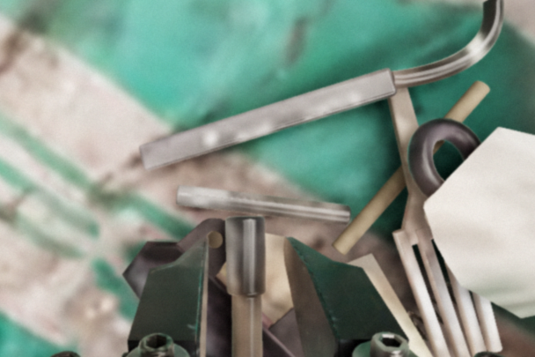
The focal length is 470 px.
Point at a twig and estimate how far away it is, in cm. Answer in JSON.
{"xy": [369, 218], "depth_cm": 15.5}
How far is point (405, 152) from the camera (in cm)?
14.8
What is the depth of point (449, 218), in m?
0.131
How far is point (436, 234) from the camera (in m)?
0.132
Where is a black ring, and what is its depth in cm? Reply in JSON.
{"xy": [425, 136], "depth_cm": 13.8}
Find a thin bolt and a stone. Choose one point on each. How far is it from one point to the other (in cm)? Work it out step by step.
Thin bolt: at (334, 217), depth ≈ 15.4 cm
Stone: at (530, 196), depth ≈ 13.3 cm
Difference in the image plane ≈ 5.1 cm
Depth difference = 15.4 - 13.3 = 2.1 cm
Distance = √(difference in the image plane² + depth difference²) = √(5.1² + 2.1²) = 5.5 cm
